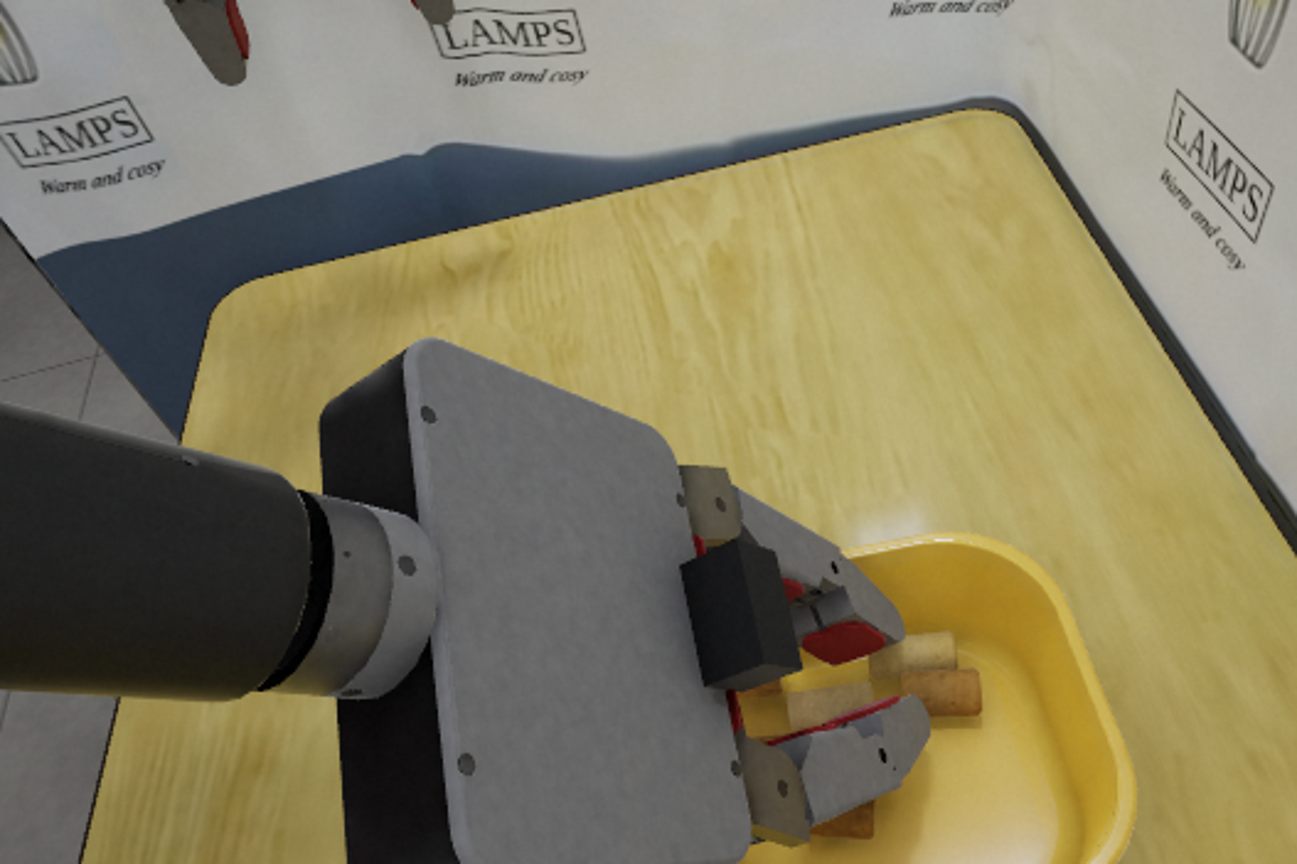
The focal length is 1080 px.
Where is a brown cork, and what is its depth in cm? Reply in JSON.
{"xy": [963, 692], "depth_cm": 47.4}
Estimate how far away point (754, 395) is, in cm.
64.4
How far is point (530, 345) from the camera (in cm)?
70.5
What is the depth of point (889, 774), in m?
0.408
